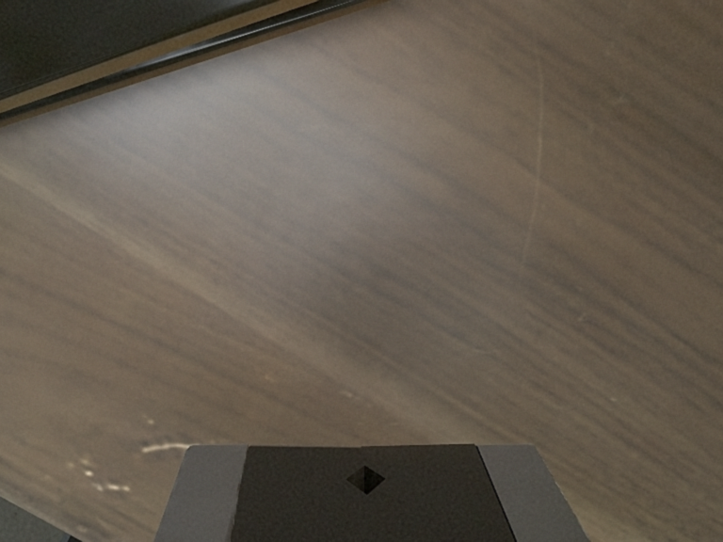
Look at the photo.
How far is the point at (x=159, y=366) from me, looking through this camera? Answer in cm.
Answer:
26.7
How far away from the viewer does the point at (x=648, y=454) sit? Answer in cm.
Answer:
28.4
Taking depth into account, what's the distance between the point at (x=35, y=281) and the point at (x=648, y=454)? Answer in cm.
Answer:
22.8
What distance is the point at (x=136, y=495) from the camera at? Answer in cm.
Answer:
27.9
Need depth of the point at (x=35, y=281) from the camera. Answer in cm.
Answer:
25.7
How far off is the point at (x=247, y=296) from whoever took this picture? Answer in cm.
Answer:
26.2
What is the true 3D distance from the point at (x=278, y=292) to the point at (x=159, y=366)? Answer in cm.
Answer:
5.1
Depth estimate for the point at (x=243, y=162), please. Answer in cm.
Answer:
25.0
